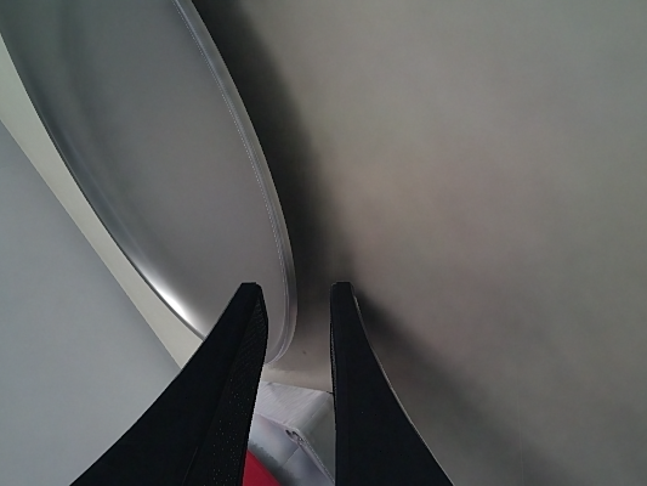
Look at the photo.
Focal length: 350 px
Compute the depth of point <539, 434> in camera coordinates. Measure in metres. about 0.082 metres
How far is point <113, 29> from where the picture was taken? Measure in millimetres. about 126 millimetres
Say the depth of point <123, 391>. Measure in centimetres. about 39.1 centimetres
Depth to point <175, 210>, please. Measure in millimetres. about 173 millimetres
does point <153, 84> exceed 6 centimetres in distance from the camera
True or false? true
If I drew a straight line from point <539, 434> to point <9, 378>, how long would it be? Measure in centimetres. about 45.3 centimetres
